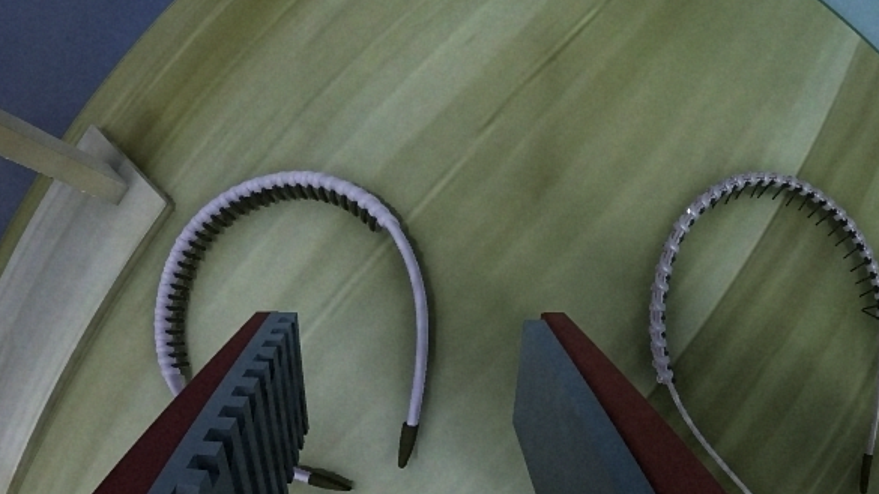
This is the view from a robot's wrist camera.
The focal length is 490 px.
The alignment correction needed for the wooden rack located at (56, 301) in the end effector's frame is 0.206m left and 0.041m down.
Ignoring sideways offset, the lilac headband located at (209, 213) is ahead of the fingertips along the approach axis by 0.144m.
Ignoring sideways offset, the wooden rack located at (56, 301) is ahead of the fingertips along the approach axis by 0.154m.
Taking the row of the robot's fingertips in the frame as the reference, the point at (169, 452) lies below it.
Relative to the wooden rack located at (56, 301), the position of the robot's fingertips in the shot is lower.
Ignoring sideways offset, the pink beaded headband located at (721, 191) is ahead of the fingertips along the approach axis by 0.105m.
